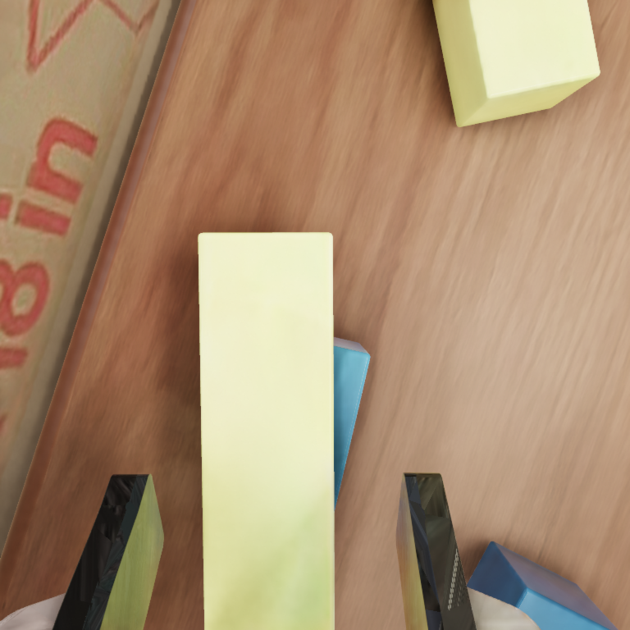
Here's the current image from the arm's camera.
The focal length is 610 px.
<question>Which is farther away in this picture, the spot at pixel [538, 207] or the long yellow block at [273, 432]?</question>
<answer>the spot at pixel [538, 207]</answer>
<question>Depth to the spot at pixel [498, 207], please. Measure in centimetres.</question>
<answer>17.8 cm</answer>
<question>Which is closer to where the photo was taken from, the spot at pixel [146, 30] or the spot at pixel [282, 545]?</question>
<answer>the spot at pixel [282, 545]</answer>
<question>Report the point-to-point distance between the long yellow block at [273, 432] and the spot at pixel [568, 599]. Measure in centimetres.</question>
<answer>9.5 cm</answer>
<question>Quick one: depth of the spot at pixel [568, 599]? Measure in centimetres.</question>
<answer>16.3 cm</answer>
